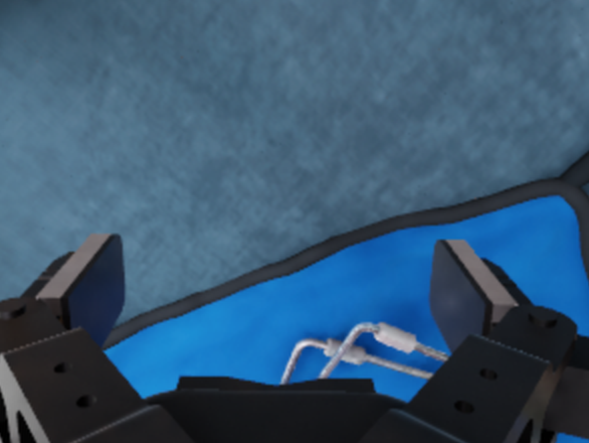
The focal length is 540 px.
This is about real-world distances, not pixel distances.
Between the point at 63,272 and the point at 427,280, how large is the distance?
0.194 meters

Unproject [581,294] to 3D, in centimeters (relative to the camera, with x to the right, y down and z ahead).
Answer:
(14.2, 3.4, 27.6)

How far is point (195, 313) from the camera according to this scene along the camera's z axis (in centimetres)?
28.3

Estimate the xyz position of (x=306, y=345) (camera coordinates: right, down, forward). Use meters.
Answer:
(0.006, 0.059, 0.277)

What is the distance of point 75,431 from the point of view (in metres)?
0.068

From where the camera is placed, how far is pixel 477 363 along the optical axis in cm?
8.3

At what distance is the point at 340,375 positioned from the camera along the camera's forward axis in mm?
296

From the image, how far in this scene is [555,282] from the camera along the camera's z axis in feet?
0.892

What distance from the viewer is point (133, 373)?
0.297 metres

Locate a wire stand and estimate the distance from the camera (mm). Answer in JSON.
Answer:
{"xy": [340, 349], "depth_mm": 265}

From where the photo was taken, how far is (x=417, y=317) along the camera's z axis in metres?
0.281

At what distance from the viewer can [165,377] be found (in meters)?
0.296
